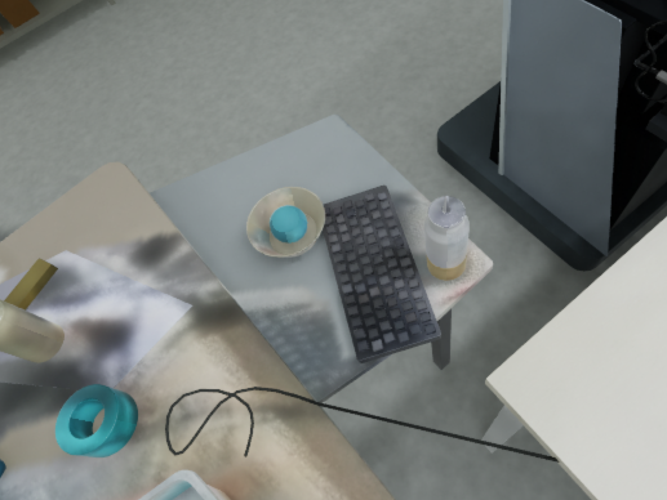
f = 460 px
Guess how far the spot at <417, 309> is from the lens.
=> 69.1 centimeters
Using depth, how far is the ball at <292, 228> from the spot at <622, 280>?
=> 48.7 centimeters
How far is the ball at <292, 228> from me, looking through this camera?
=> 76.6 centimeters
Which one is closer up, the computer keyboard at <377, 300> or the squeeze bottle at <441, 227>?
=> the squeeze bottle
Order the spot at <364, 339> and the spot at <591, 433> by distance to the camera: which is closest?
=> the spot at <591, 433>
How far does the camera sit from the spot at <545, 102>?
=> 105.1 centimeters
